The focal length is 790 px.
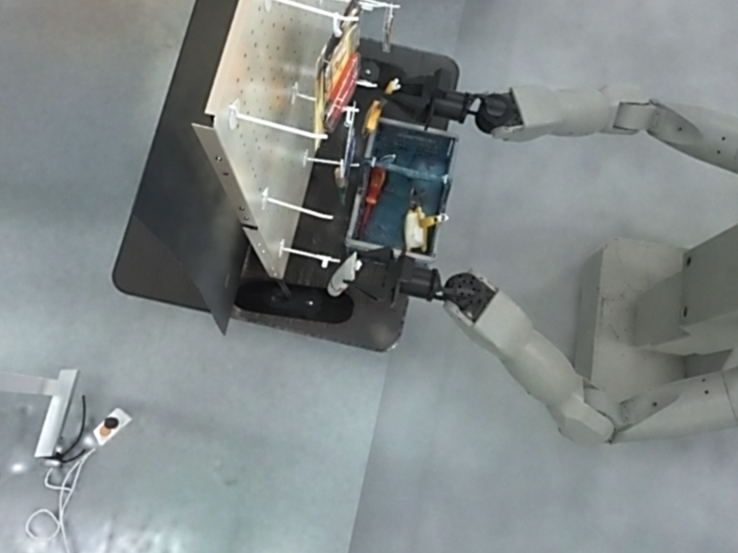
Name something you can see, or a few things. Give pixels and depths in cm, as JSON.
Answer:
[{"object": "white paint roller", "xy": [415, 231], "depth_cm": 180.6}]

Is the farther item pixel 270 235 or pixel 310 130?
pixel 310 130

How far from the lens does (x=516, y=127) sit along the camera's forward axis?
1.525 metres

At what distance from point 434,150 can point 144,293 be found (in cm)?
75.8

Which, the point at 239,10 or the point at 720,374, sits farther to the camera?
the point at 720,374

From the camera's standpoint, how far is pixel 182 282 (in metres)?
1.825

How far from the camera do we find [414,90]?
5.006 ft

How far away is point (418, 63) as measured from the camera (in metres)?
1.941

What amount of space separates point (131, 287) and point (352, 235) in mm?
519

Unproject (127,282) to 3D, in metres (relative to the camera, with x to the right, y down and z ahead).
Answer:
(-0.551, 0.013, 1.822)

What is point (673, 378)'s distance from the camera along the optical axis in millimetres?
2276

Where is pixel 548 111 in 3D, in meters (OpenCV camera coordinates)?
(0.360, -0.332, 1.559)

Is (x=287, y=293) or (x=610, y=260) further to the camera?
(x=610, y=260)

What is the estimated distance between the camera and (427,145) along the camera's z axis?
190.1 cm

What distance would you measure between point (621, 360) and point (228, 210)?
146.3 centimetres

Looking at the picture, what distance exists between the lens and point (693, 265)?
1.763 m

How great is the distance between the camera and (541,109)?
155.0 centimetres

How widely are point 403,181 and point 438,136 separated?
0.163 m
